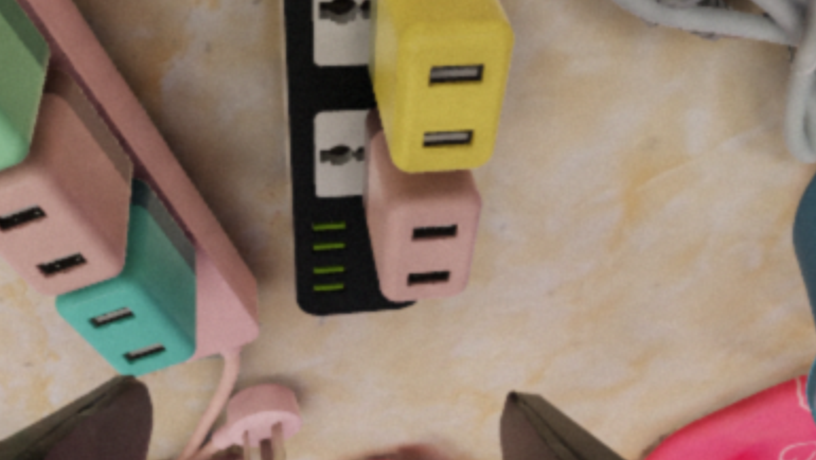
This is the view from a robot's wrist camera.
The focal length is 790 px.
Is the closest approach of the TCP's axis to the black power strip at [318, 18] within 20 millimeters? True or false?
True
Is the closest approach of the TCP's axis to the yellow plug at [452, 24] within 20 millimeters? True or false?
False
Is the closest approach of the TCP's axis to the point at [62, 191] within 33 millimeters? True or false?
False
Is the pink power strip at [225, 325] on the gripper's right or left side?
Left
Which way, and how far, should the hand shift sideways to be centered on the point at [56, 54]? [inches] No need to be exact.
Left by 3 inches
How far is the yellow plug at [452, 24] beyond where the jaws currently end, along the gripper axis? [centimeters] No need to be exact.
About 8 centimeters
